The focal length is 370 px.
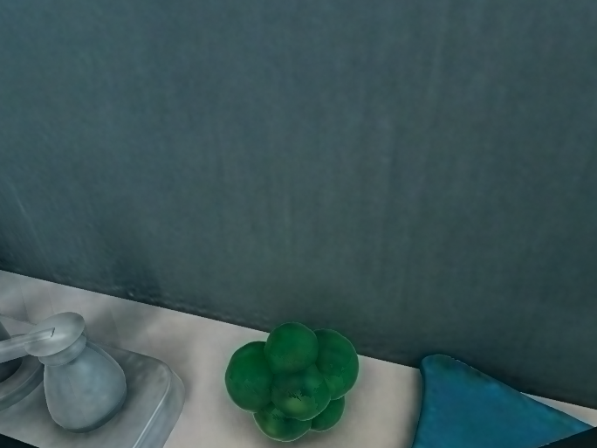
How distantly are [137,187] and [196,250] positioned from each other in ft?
0.14

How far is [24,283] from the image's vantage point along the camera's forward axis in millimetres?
232

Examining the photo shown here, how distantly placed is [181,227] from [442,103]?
12.5 centimetres

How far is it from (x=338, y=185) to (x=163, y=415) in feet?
0.39

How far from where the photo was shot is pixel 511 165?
121 millimetres

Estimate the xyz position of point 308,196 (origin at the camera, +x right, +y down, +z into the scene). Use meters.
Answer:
(0.004, -0.011, 0.148)

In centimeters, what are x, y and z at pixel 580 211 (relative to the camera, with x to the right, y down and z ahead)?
(9.0, -0.4, 12.3)

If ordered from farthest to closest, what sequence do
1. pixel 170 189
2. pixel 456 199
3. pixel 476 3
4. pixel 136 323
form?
1. pixel 136 323
2. pixel 170 189
3. pixel 456 199
4. pixel 476 3

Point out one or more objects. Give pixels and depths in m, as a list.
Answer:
- tap handle (65,354): 0.128 m

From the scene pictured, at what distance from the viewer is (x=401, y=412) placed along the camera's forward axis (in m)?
0.17

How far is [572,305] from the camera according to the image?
0.471 ft

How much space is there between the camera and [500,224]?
5.25 inches

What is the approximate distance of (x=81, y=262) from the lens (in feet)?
0.72

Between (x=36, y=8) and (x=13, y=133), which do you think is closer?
(x=36, y=8)

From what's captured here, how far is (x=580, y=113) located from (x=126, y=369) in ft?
0.64

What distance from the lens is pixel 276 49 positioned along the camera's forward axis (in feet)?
0.39

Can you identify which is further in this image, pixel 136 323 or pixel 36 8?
pixel 136 323

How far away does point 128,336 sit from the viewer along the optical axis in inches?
7.78
